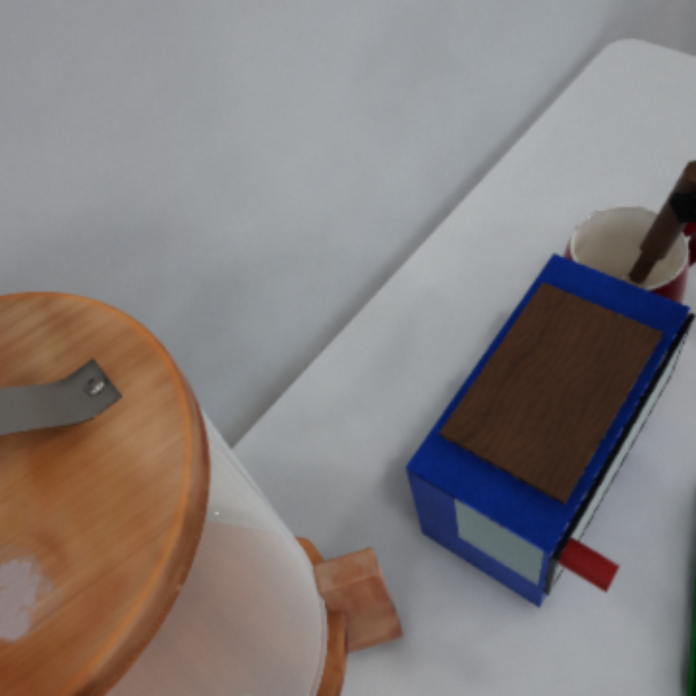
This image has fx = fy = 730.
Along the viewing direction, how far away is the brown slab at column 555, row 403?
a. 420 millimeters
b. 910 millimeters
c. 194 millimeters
a. 420 millimeters
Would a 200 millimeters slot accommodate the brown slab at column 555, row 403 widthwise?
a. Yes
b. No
a. Yes
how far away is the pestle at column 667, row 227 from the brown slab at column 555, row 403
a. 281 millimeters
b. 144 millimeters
b. 144 millimeters
